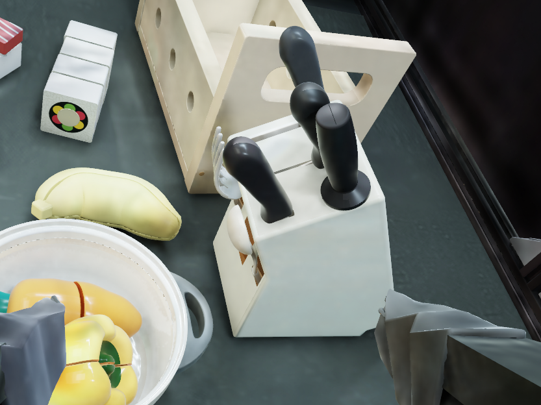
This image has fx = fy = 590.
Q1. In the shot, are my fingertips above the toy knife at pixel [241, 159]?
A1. No

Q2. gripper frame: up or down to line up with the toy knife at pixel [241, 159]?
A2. Down

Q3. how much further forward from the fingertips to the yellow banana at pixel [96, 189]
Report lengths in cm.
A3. About 23.7cm

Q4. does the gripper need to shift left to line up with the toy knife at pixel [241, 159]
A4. No

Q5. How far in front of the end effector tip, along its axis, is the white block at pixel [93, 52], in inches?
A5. About 14.0in

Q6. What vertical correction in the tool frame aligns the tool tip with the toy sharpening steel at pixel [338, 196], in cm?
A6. Down 4.4cm

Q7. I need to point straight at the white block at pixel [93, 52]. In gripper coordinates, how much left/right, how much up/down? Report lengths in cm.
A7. Left 9.0cm and down 2.0cm

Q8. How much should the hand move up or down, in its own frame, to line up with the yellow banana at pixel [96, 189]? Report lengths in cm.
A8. Down 7.8cm

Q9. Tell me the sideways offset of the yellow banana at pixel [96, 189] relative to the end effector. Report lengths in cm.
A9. Left 7.3cm

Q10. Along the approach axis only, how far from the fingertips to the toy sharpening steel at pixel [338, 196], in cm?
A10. About 15.1cm

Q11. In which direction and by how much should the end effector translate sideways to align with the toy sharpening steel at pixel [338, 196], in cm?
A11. Right 5.7cm

